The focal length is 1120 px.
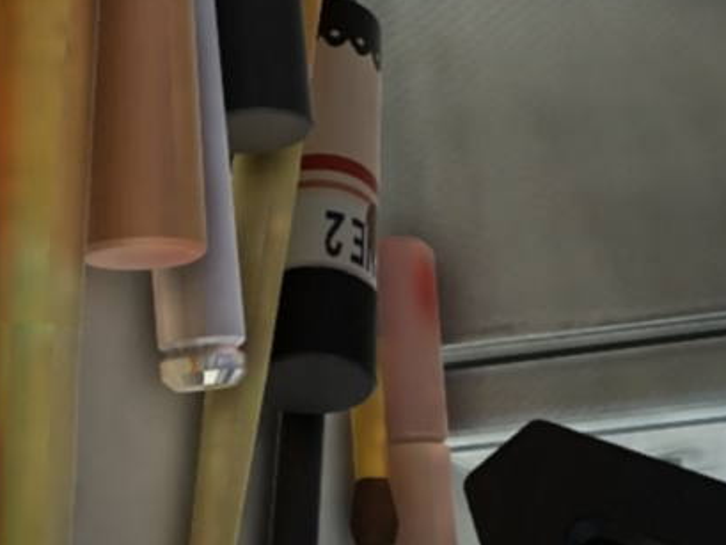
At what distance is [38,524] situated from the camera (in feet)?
0.334

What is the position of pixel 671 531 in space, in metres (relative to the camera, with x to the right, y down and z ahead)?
(0.034, 0.029, 0.121)

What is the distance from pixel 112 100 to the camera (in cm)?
12.8

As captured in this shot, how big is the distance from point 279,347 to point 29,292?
62 mm

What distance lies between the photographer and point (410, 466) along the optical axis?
21.3cm

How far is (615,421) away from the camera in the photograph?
226 millimetres

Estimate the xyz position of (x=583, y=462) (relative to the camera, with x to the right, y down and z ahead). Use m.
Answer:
(0.026, 0.023, 0.131)

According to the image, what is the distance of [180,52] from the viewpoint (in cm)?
13.2

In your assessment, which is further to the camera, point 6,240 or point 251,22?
point 251,22

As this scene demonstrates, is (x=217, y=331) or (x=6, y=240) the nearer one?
(x=6, y=240)

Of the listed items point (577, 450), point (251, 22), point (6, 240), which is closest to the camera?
point (6, 240)

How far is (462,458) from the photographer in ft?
0.878

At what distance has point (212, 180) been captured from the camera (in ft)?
0.479

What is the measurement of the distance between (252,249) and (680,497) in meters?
0.072

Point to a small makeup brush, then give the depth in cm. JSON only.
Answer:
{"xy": [380, 531], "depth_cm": 20.3}

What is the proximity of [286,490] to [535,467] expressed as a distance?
5.1 centimetres

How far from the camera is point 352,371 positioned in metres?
0.166

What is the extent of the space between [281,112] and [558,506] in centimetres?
6.6
